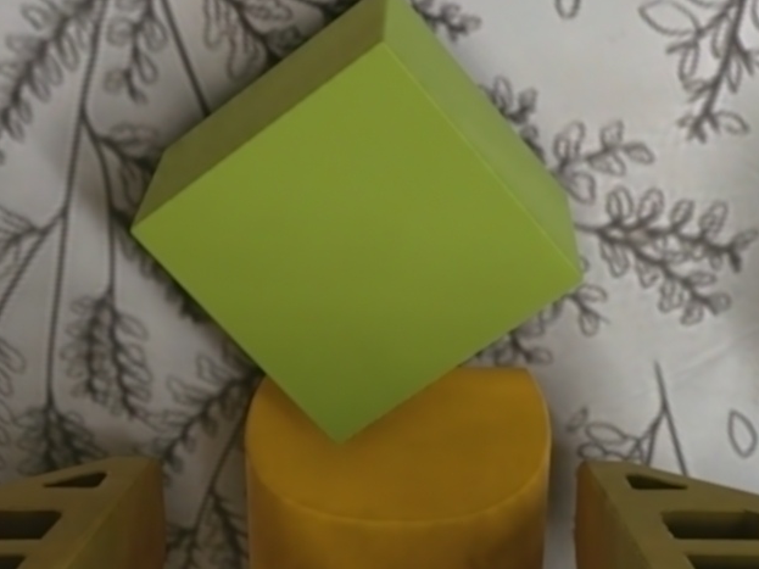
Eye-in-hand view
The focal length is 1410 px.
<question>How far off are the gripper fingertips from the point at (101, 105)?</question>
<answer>It's 5.5 centimetres.</answer>
